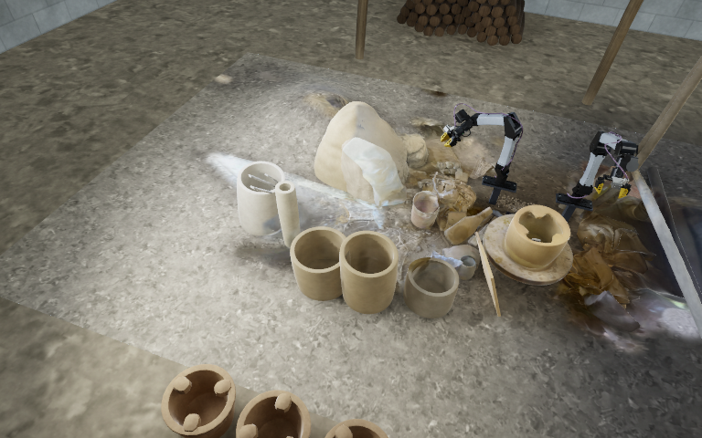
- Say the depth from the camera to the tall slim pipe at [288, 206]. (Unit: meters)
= 2.21
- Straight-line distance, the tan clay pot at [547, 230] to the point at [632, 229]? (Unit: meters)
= 0.77
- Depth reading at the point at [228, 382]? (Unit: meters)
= 1.71
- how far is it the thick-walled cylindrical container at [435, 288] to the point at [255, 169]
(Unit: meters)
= 1.22
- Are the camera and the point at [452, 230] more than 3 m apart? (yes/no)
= No
